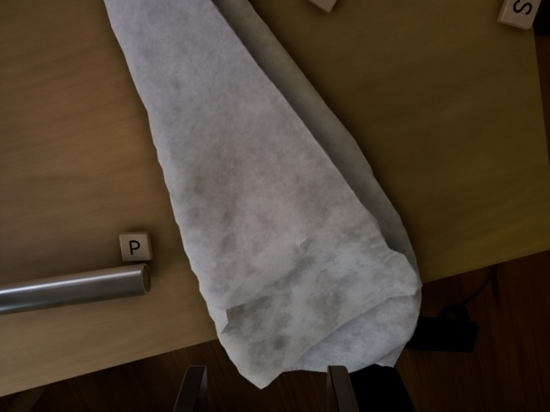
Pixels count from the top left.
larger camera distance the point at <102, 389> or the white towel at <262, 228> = the point at <102, 389>
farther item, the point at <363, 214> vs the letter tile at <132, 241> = the letter tile at <132, 241>
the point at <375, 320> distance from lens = 31 cm
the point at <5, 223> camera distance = 29 cm
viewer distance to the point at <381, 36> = 26 cm
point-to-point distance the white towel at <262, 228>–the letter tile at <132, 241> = 9 cm
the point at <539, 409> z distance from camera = 124 cm
